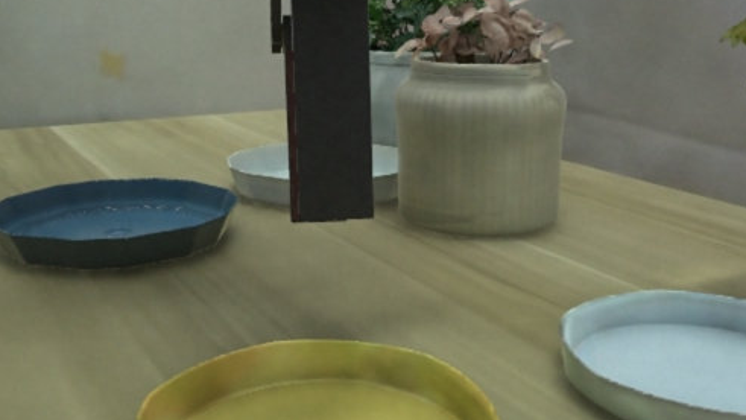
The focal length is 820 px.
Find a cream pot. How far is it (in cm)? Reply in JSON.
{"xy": [508, 108], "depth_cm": 45.8}
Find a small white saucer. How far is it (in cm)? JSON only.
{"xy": [629, 365], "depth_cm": 31.5}
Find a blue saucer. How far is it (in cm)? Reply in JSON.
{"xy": [149, 209], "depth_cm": 53.2}
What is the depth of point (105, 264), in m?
0.418
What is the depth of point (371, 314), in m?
0.370
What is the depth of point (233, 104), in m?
0.958
